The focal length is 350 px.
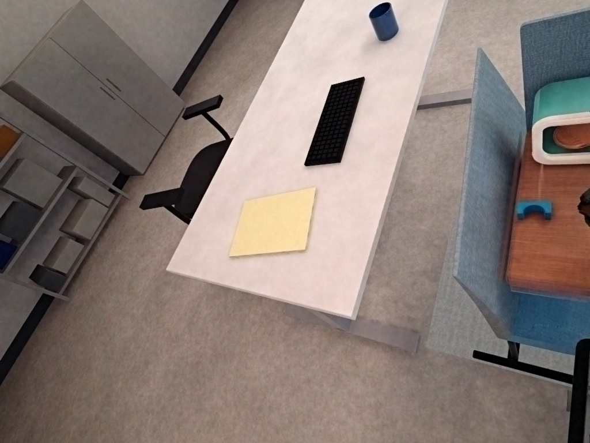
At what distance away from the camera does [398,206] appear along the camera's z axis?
1757 millimetres

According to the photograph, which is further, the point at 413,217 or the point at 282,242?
the point at 413,217

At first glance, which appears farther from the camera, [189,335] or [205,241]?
[189,335]

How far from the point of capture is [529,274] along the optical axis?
0.71 meters

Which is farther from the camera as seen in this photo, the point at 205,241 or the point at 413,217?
the point at 413,217

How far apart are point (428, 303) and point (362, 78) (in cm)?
91.6

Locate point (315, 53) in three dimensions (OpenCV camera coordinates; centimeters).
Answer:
(8.6, -70.1, 148.2)

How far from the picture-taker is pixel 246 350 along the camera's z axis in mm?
1798

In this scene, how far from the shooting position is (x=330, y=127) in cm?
116.7

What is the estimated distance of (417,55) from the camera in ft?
3.76

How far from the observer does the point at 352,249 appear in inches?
35.52

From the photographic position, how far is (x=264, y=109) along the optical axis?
4.823ft

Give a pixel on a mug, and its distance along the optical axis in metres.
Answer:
[385, 33], 1.241 metres

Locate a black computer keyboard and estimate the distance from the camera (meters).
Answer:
(340, 123), 1.142 meters

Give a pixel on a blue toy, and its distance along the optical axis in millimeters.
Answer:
(544, 206), 736 millimeters

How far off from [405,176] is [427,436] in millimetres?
1152

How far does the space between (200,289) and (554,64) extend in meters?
2.00

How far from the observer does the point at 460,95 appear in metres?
1.86

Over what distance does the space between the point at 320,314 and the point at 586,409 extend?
0.88 m

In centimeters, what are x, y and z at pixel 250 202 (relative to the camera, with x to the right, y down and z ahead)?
(-14.9, -6.3, 119.7)
